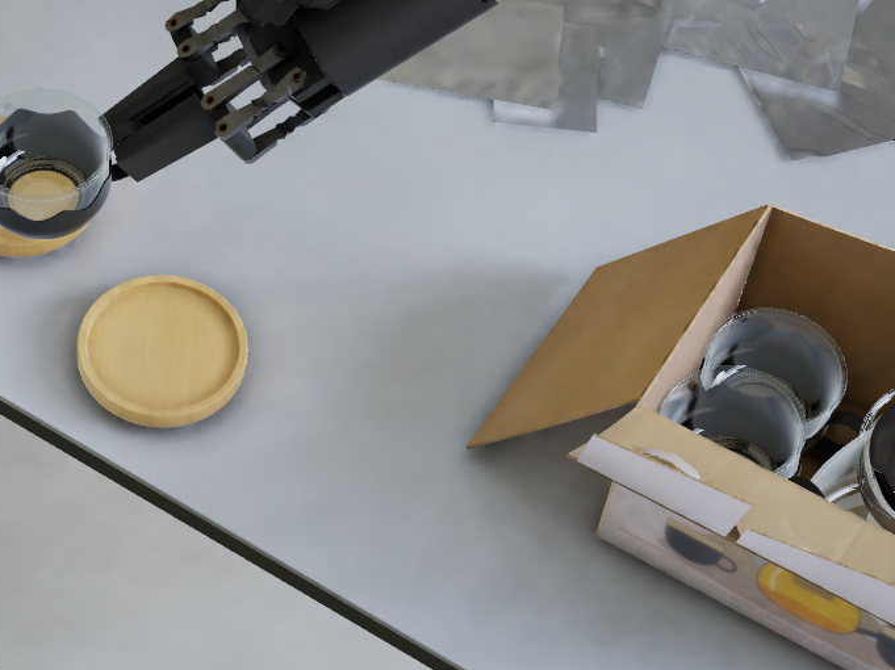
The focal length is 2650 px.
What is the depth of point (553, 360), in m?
1.42
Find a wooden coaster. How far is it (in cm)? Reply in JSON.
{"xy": [157, 359], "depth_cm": 142.9}
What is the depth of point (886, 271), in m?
1.36
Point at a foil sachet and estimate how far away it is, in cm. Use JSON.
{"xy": [580, 70], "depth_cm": 157.1}
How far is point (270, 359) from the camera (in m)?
1.45
